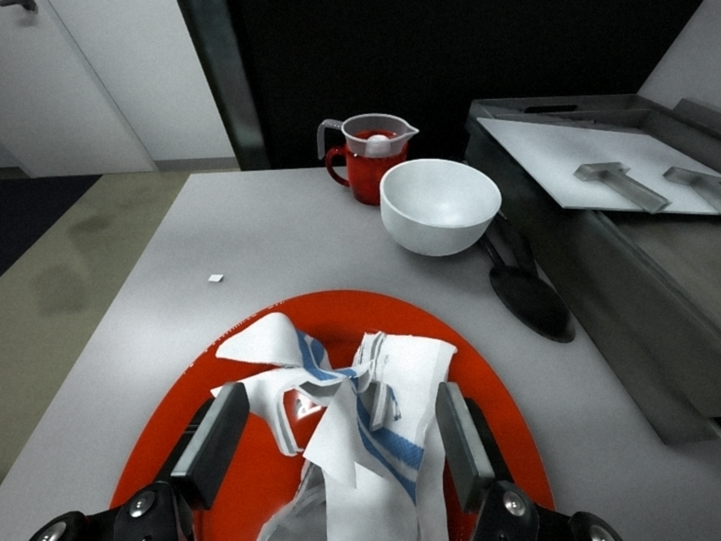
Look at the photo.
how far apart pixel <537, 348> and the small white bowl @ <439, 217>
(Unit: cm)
approx 18.7 centimeters
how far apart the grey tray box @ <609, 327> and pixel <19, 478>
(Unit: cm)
approx 47.4 centimeters
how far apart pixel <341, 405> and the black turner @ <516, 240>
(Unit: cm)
approx 29.1 centimeters
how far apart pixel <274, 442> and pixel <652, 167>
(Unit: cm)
approx 50.9 centimeters
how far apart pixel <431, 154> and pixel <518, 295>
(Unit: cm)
approx 36.1 centimeters
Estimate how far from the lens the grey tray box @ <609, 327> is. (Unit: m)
Roughly 0.227 meters from the viewpoint.
